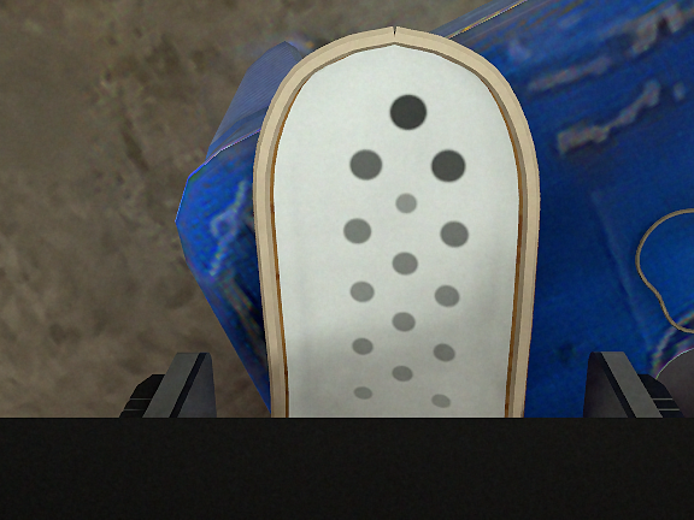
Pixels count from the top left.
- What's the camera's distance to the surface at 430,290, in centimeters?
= 18.8
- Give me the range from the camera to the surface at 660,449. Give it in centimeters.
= 2.6
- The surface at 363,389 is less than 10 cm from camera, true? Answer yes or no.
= no
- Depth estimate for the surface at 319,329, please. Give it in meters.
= 0.196
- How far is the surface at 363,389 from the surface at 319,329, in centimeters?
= 2.3
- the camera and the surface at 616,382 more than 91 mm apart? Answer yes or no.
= yes
